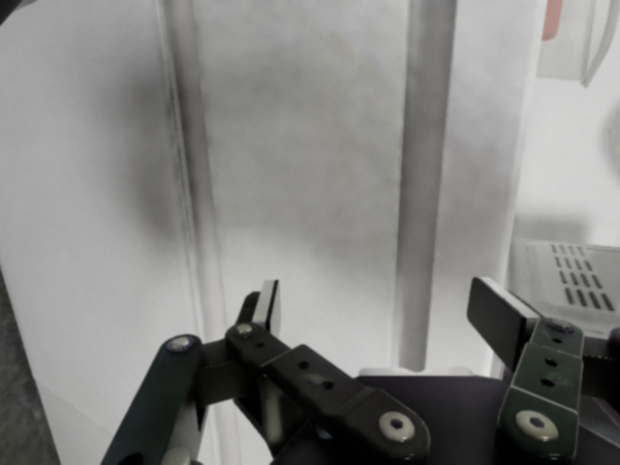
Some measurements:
Input: What depth does the camera see the point at [607, 374] at?
Output: Depth: 9.7 cm.
Input: Checking: how far is the point at [134, 182] from my camera right now?
Output: About 33.6 cm from the camera.
Input: I want the depth gap: how far behind the point at [213, 47] is the point at [97, 327]?
Output: The gap is 22.2 cm.
Input: Tell me how far it is between the point at [194, 223] and the point at [212, 38].
Output: The distance is about 16.7 cm.
Input: How far is the point at [466, 441] from me, looking through this camera?
Output: Around 6.7 cm.
